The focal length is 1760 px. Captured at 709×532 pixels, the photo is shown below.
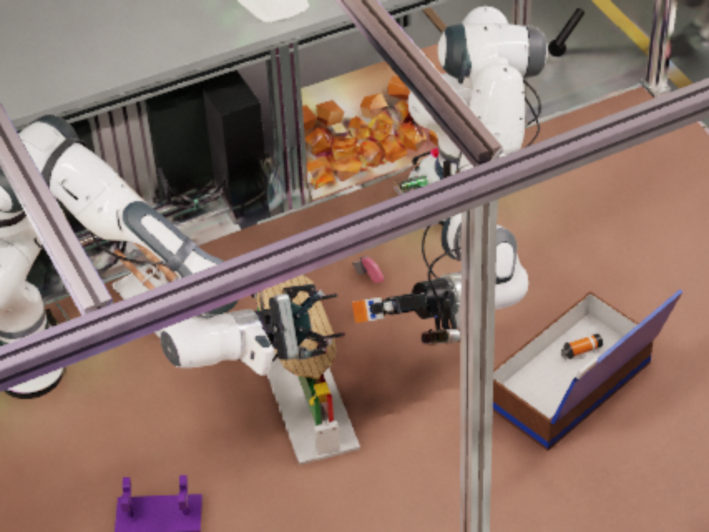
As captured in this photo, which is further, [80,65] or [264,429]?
[80,65]

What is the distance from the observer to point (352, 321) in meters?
3.864

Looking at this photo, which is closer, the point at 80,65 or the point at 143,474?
the point at 143,474

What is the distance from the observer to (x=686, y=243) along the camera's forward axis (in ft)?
13.109

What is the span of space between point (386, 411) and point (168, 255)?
73.9 centimetres

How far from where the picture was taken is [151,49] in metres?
4.545

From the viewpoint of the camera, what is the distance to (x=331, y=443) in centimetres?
357.9

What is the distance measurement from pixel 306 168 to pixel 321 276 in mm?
1024

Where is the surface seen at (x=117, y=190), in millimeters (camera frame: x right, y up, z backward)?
(-430, 137, -3189)

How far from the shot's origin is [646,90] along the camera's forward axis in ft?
14.340

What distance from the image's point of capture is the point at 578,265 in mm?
3960

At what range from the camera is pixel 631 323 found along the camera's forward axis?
12.173ft

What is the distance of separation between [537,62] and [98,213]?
0.927m

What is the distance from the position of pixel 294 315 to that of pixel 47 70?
1.467 metres

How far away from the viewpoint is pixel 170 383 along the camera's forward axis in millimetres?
3760

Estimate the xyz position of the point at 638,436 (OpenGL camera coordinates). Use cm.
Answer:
(58.5, -35.1, -361.7)

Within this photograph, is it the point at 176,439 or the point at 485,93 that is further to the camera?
the point at 176,439
